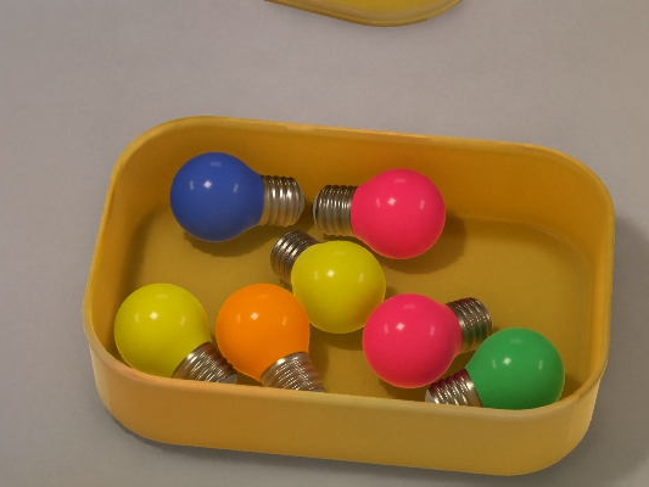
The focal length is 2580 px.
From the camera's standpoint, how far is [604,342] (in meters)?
1.150

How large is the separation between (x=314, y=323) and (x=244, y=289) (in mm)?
40

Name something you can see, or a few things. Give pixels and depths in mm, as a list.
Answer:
- blue light bulb (206, 182): 1224 mm
- orange light bulb (279, 323): 1170 mm
- pink light bulb (385, 217): 1219 mm
- yellow light bulb (323, 270): 1190 mm

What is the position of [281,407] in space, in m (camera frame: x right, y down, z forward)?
(-0.019, 0.072, 1.139)

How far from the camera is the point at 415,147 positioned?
1.236 m

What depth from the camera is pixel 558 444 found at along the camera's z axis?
1154 millimetres

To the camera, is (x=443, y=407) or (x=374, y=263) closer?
(x=443, y=407)

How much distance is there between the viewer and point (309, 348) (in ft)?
3.974

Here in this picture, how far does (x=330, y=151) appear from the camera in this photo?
1244 millimetres

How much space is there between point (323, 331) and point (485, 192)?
109mm

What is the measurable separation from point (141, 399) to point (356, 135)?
0.580 feet

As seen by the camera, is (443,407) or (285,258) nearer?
(443,407)

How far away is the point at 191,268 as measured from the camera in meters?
1.243

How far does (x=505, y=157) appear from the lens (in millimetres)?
1234

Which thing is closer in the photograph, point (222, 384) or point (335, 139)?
point (222, 384)

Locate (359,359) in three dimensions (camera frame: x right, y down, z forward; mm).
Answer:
(17, 54, 1207)

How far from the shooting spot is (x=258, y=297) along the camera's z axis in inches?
46.25

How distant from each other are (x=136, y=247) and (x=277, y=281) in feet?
0.234
